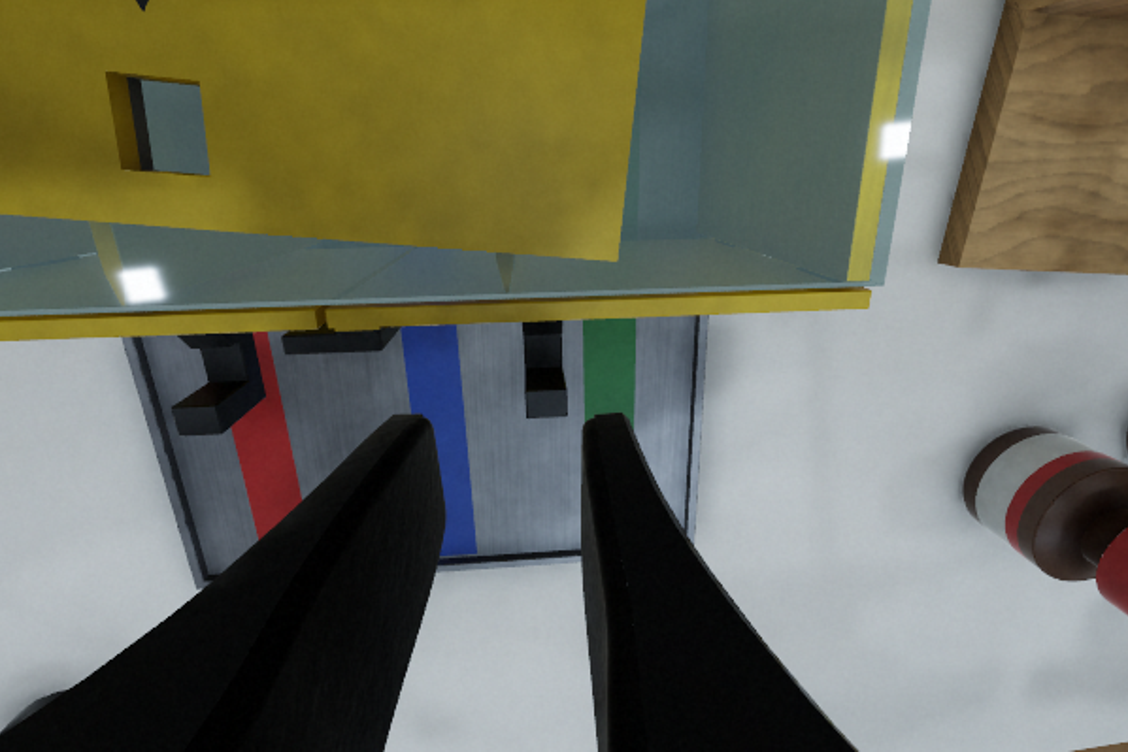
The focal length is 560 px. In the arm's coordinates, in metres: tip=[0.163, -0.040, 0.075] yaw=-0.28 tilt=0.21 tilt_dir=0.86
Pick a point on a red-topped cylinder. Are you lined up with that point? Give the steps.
Red-topped cylinder: pixel (1098, 517)
Spot straight below the gripper: (517, 331)
Gap right in the image: about 0.172 m
Gap up in the image: about -0.055 m
Image right, in the arm's axes = (cos(yaw), sin(yaw)) = (cos(-0.28), sin(-0.28)) = (0.961, -0.276)
Image up, in the arm's axes = (-sin(yaw), cos(yaw)) = (0.276, 0.961)
Move = gap right * image right + gap up * image up = 0.172 * (0.961, -0.276) + (-0.055) * (0.276, 0.961) = (0.150, -0.100) m
Goal = tip + move = (0.163, -0.040) + (0.150, -0.100) = (0.313, -0.140) m
Distance to move = sqrt(0.150^2 + (-0.100)^2) = 0.180 m
Lined up (within 0.02 m)? 0.180 >= 0.02, so no
